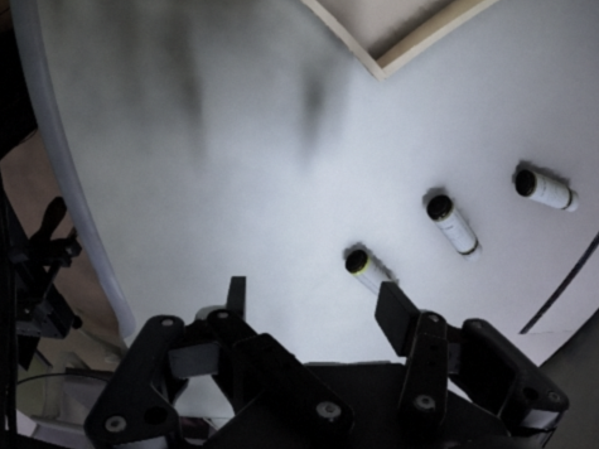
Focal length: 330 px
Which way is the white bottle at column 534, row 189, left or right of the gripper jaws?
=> right
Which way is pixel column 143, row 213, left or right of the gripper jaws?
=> left
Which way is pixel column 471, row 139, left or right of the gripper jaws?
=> right
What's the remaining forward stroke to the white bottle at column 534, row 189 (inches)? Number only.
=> 2.3
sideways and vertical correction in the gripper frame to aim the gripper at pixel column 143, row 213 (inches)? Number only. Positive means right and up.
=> -5.0, 0.6
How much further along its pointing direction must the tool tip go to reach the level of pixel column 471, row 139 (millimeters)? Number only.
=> 74
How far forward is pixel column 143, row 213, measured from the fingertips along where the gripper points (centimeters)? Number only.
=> 12.4
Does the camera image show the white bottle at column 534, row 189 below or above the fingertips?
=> above
